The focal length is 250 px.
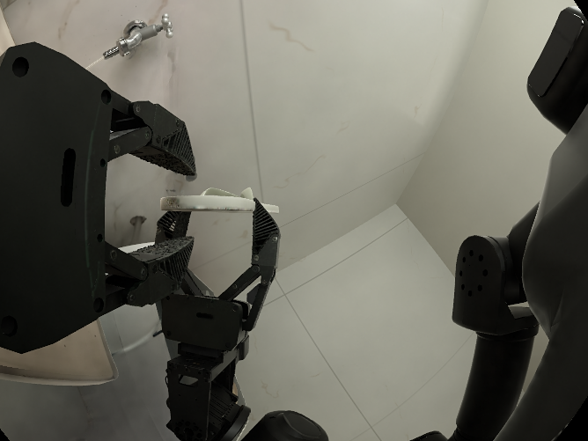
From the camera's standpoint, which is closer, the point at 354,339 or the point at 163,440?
the point at 163,440

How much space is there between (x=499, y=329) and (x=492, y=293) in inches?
1.58

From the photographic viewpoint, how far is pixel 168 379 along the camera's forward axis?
6.62 inches

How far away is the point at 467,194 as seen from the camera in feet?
4.596

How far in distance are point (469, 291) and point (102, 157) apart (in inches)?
12.96

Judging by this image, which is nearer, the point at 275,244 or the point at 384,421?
the point at 275,244

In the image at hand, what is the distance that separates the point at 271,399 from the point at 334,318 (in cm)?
72.8

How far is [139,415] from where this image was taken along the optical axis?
31.5 cm

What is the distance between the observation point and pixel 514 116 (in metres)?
0.862

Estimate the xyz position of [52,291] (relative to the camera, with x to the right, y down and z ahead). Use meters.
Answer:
(-0.063, 0.020, 0.041)

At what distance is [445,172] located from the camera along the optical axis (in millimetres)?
1502

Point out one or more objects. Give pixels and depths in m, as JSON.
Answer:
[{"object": "flip flop", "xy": [211, 202], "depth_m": 0.185}, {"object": "chrome tap", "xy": [138, 34], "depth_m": 0.259}]

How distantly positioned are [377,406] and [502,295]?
1.710 metres

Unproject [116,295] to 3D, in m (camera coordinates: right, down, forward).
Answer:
(-0.081, 0.036, 0.089)

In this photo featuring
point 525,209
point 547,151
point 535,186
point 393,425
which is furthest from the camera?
point 393,425

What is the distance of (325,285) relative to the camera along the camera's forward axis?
1781 mm

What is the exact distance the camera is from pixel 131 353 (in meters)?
0.382

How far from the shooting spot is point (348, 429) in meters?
1.238
